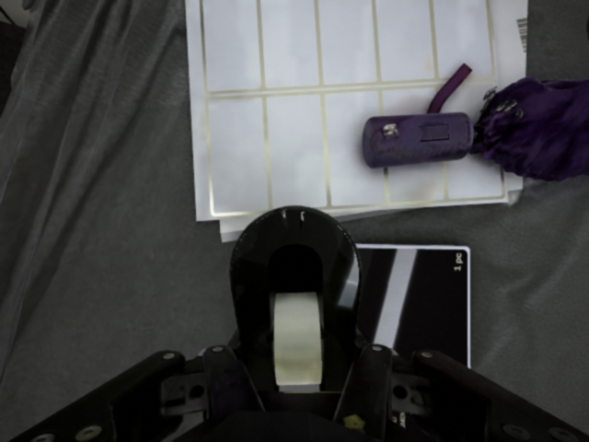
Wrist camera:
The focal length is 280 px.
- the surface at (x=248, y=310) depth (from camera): 13.1 cm.
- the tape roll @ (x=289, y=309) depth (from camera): 12.5 cm.
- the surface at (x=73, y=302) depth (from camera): 24.4 cm.
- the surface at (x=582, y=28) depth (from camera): 25.5 cm.
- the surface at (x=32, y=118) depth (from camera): 23.4 cm.
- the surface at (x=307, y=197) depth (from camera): 24.4 cm.
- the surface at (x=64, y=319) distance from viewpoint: 24.3 cm.
